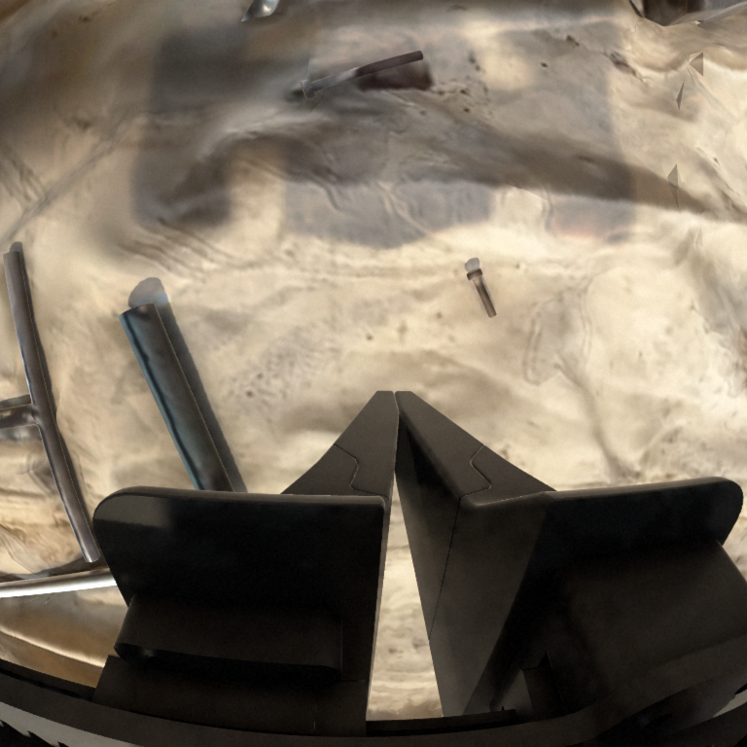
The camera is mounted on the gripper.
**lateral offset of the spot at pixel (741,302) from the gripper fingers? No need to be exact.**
right by 6in

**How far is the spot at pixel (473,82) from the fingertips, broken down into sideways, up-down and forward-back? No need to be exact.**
right by 2in / up by 4in / forward by 4in

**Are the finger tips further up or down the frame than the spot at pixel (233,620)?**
up

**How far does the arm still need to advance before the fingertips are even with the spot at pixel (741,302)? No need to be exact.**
about 2in

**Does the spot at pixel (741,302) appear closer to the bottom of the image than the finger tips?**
no

